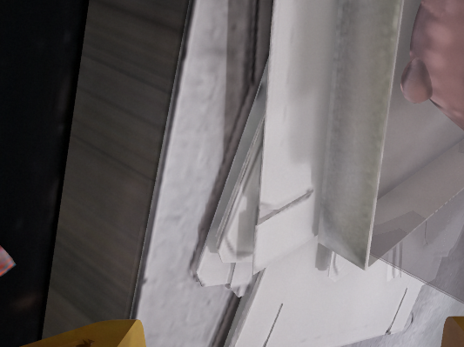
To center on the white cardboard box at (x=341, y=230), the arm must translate right.
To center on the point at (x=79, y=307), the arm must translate left.
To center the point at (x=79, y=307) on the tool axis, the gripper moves 0.053 m to the left and 0.047 m down.
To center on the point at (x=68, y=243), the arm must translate left.
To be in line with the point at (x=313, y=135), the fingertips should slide 0.008 m to the right.
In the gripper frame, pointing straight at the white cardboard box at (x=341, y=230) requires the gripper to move down.
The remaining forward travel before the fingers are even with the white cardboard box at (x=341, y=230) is 0.081 m.
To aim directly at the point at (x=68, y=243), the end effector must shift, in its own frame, down.
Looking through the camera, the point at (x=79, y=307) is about 0.167 m away.
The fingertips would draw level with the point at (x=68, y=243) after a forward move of 0.068 m.
